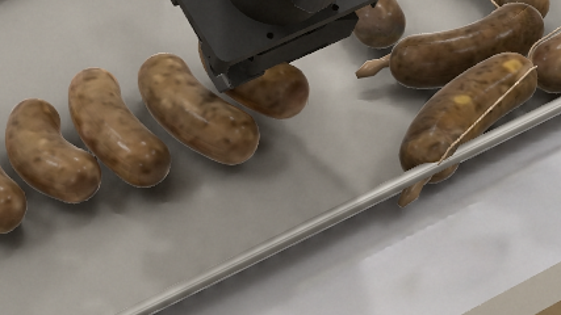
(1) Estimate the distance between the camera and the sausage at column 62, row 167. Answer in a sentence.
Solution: The sausage at column 62, row 167 appears at a camera distance of 73.1 cm.
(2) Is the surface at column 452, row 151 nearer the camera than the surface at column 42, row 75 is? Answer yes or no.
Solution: Yes.
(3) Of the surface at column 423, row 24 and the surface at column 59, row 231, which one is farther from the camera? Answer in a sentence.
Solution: Between the surface at column 59, row 231 and the surface at column 423, row 24, the more distant from the lens is the surface at column 423, row 24.
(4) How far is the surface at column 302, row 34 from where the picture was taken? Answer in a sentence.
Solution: Measured from the camera, the surface at column 302, row 34 is 69.5 cm away.
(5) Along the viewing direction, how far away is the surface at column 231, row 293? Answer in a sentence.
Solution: The z-distance from the camera to the surface at column 231, row 293 is 69.1 cm.
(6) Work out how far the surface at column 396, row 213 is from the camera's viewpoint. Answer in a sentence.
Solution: The distance from the camera to the surface at column 396, row 213 is 72.5 cm.
